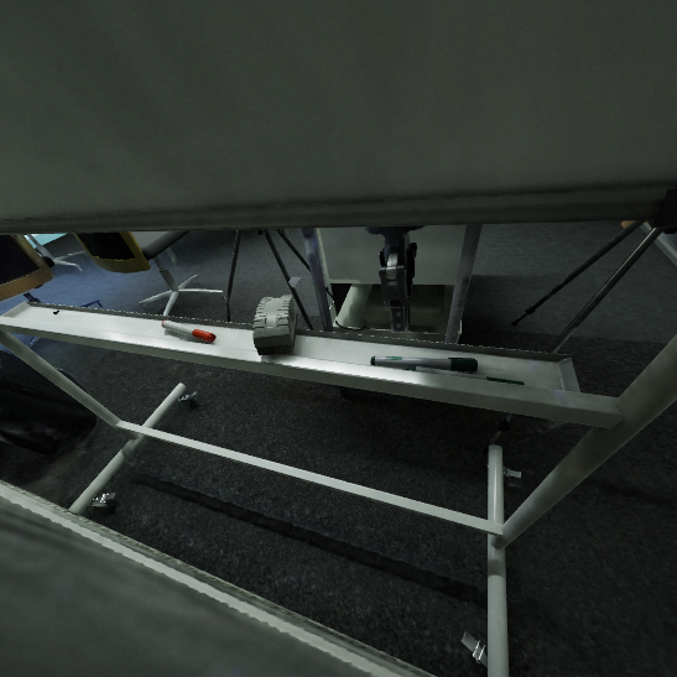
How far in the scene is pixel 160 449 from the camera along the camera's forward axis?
3.731 feet

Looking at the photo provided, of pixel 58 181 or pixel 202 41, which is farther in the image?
pixel 58 181

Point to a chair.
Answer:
(118,255)

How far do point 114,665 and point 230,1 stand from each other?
0.35m

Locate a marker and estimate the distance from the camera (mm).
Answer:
(395,362), 396 mm

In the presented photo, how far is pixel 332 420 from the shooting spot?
1.12m

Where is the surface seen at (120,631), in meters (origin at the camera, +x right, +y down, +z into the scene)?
(-0.113, 0.154, 0.134)

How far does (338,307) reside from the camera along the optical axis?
1.24 meters

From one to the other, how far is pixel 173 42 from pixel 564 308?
1732mm

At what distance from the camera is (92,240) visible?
158.2 cm

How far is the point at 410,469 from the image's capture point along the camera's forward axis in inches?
36.22

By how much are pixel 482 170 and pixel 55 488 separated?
1660 mm

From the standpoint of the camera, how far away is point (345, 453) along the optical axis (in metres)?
1.00

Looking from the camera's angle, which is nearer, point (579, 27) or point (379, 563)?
point (579, 27)

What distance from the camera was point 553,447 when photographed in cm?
90.3

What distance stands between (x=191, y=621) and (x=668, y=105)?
46.7 cm

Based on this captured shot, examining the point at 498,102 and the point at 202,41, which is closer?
the point at 498,102

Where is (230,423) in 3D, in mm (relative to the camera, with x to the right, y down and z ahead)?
(-458, 380, 1183)

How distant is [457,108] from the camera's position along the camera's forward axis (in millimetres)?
192

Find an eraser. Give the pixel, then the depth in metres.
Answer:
[281,313], 0.433 metres
